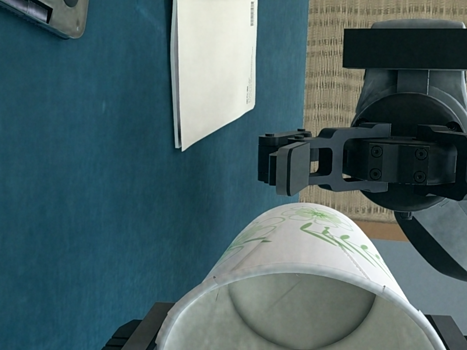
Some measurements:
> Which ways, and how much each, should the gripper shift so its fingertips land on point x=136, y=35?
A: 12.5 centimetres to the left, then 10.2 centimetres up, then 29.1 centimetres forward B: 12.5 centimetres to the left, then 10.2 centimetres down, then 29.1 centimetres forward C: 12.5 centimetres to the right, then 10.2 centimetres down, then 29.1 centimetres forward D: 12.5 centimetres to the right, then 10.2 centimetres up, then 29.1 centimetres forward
A
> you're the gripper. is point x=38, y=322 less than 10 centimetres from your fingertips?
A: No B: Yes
A
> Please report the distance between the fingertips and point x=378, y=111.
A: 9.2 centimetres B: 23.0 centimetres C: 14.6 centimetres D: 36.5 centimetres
B
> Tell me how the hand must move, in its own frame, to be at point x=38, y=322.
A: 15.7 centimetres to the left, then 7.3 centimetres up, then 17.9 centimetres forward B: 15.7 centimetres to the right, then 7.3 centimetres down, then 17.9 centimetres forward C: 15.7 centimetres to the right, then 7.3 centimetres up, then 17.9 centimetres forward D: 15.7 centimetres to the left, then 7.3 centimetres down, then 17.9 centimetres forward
D
